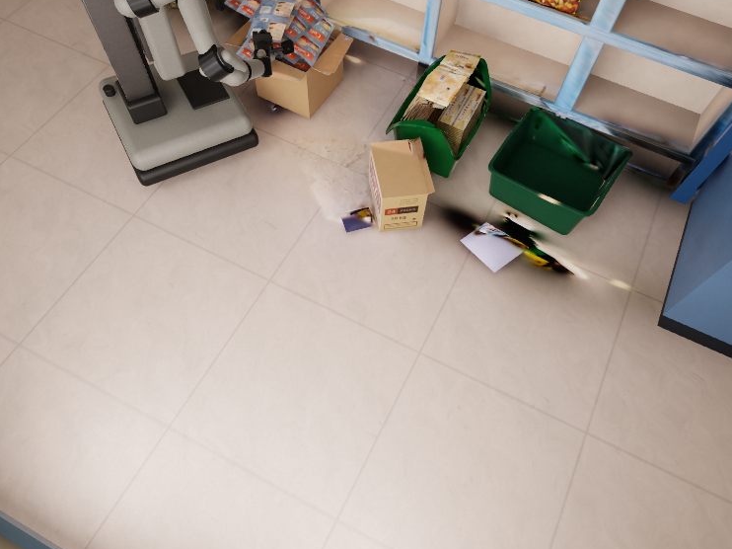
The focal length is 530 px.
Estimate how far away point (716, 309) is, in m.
1.713
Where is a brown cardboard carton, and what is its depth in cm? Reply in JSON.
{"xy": [392, 218], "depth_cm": 200.0}
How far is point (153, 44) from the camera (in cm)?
176.2
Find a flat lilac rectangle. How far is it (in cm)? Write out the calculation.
Location: (487, 242)
Edge pixels: (477, 228), (511, 260)
Apparent size = √((511 - 477)² + (260 - 228)²) = 47 px
True size ≈ 18.2 cm
Depth = focal length × true size / apparent size = 530 × 18.2 / 47 = 205.2 cm
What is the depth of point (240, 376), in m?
1.781
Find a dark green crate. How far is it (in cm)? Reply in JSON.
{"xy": [544, 155], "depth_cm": 228.6}
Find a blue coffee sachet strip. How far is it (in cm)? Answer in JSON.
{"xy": [275, 24], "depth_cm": 198.9}
